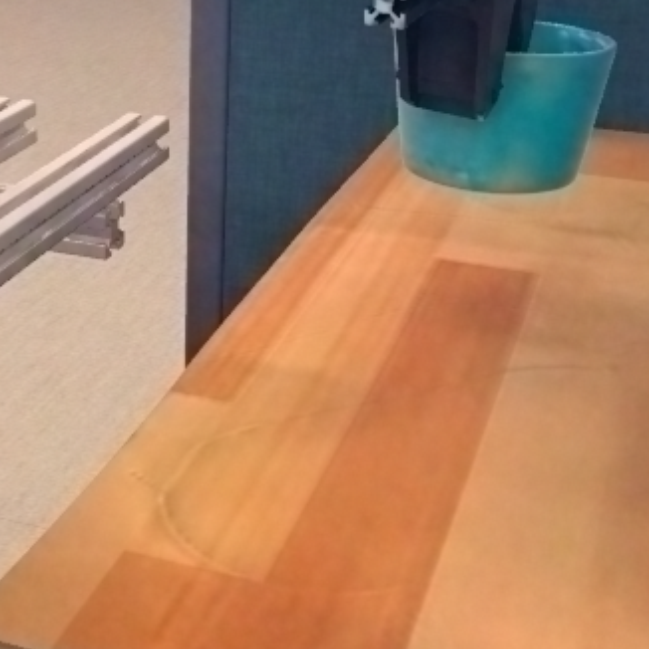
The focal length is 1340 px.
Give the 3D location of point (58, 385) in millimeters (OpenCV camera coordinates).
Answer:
(-294, 68, 1463)

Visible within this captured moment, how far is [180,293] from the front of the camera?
1714mm

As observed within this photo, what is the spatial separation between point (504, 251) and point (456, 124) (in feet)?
0.279

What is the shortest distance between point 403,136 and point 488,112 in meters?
0.035

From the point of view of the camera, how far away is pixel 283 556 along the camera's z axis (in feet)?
0.894

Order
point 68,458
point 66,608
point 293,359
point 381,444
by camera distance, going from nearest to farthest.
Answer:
1. point 66,608
2. point 381,444
3. point 293,359
4. point 68,458

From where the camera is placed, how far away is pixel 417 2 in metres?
0.304

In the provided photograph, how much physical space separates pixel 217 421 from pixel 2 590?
3.19 inches

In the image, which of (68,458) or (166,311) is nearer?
(68,458)

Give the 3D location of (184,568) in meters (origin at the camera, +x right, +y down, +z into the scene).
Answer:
(-0.028, 0.048, 0.266)

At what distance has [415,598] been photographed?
263mm

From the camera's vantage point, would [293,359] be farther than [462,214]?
No

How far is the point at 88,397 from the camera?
1.443 m

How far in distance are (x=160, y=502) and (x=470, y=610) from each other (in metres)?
0.070

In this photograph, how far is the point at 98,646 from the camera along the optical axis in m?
0.242

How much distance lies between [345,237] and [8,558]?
0.811 m

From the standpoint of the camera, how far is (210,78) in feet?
2.019

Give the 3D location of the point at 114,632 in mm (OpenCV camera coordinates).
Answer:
(-39, 57, 246)

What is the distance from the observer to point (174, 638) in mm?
246

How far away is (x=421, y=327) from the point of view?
1.241 feet

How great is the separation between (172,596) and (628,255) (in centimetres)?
23.2

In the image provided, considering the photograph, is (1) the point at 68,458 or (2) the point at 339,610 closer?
(2) the point at 339,610

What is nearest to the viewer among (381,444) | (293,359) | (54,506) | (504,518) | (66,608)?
(66,608)
